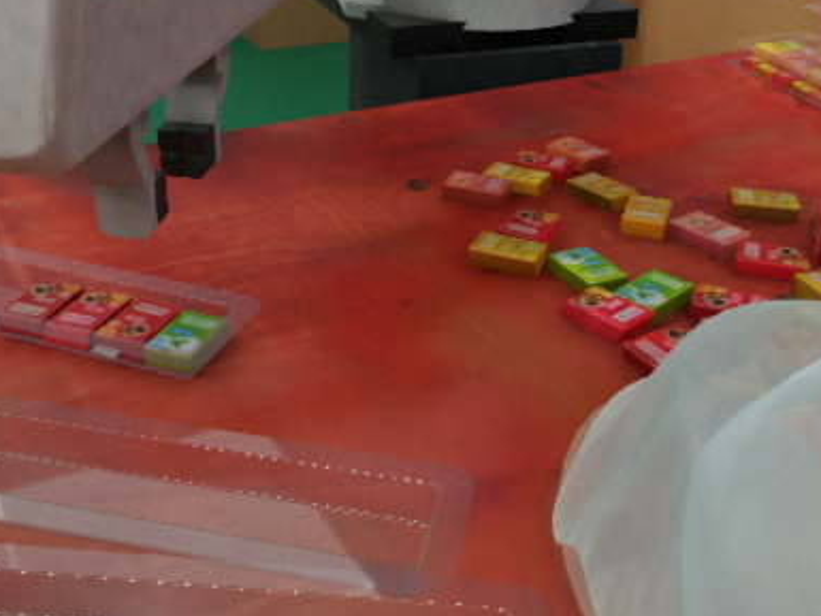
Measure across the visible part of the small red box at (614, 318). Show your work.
True size ~ 2.4 cm
Edge pixels: (574, 298), (641, 332)
Size in the image = sqrt((641 - 574)**2 + (332 - 298)**2) = 75 px
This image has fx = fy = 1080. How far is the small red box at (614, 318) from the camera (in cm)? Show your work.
Depth = focal length * true size / size in the image = 1080 * 2.4 / 75 = 34.6 cm
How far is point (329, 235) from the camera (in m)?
0.415
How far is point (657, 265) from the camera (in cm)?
39.4
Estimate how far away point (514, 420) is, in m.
0.303
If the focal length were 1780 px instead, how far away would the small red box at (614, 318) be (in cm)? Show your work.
Depth = focal length * true size / size in the image = 1780 * 2.4 / 75 = 57.0 cm
